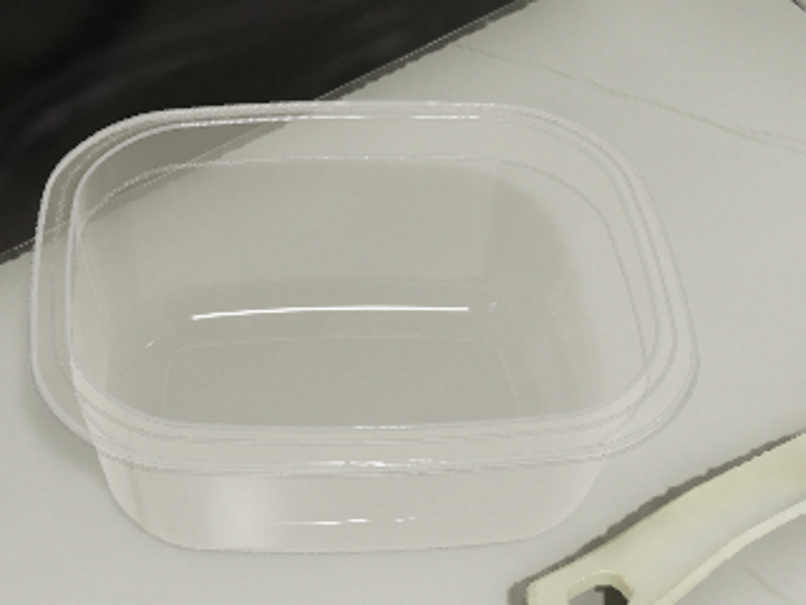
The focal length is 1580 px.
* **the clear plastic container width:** 15 cm
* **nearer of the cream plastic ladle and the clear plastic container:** the cream plastic ladle
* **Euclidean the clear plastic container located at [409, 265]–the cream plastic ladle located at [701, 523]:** 11 cm
